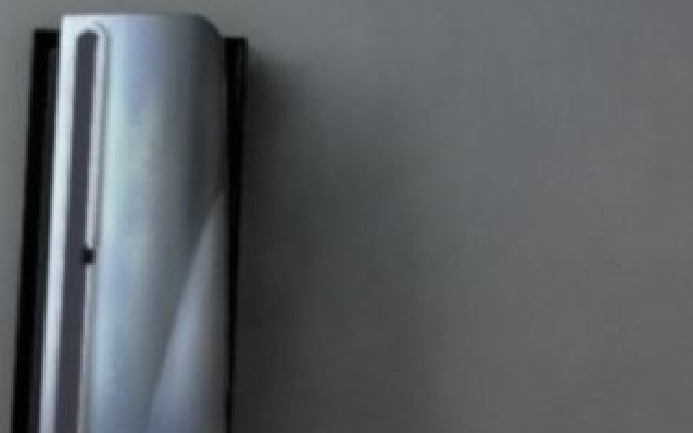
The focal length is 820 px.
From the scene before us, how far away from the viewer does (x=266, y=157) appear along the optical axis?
0.228 metres

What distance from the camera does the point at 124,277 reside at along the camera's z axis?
180 mm

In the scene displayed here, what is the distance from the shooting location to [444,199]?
235 mm

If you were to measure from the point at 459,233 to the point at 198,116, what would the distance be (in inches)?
3.47

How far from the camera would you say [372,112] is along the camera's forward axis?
0.232m

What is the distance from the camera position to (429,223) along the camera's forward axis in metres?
0.235

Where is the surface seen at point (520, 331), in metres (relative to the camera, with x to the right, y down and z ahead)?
(0.046, 0.031, 0.239)

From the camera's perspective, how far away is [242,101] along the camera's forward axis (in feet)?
0.695

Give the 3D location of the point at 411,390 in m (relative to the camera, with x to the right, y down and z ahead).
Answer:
(0.017, 0.047, 0.234)

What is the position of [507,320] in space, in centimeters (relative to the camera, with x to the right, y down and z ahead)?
(4.3, 2.8, 23.8)

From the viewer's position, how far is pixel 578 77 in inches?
9.47

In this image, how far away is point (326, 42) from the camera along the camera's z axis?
0.230 meters

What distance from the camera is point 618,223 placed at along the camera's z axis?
24.2cm
